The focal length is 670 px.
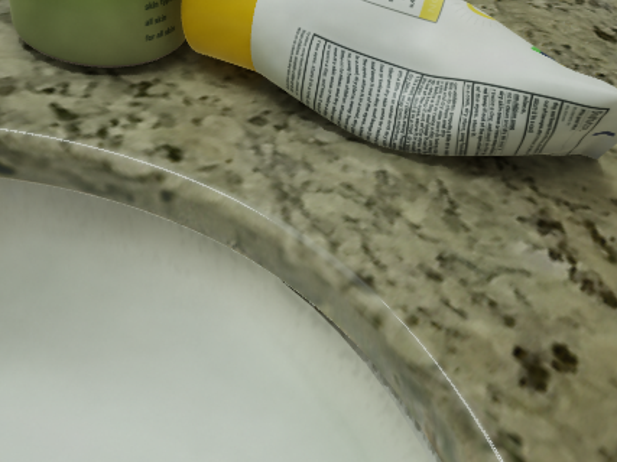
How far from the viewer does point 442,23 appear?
0.23 m

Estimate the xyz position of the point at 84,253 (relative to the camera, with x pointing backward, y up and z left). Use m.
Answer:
(-0.250, -0.008, 0.084)

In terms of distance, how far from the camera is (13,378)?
0.27 metres

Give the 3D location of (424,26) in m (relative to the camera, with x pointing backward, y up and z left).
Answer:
(-0.232, 0.070, -0.039)

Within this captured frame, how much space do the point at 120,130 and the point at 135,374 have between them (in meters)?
0.10

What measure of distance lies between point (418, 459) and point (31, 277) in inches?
6.40

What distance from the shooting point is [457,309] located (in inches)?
7.54

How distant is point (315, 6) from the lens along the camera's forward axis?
0.22 meters

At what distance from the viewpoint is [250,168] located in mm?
219

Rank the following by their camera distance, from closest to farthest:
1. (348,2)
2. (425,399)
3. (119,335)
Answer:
(425,399), (348,2), (119,335)

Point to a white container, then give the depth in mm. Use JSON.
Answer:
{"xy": [356, 41], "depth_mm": 230}

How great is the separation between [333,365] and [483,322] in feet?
0.16

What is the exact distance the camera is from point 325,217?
0.684 feet

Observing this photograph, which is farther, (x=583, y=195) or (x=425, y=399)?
(x=583, y=195)

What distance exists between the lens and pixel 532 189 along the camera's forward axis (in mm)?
236

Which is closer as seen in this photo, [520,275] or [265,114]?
[520,275]

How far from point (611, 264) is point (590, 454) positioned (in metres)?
0.07

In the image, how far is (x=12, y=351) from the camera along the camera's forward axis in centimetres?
27.0
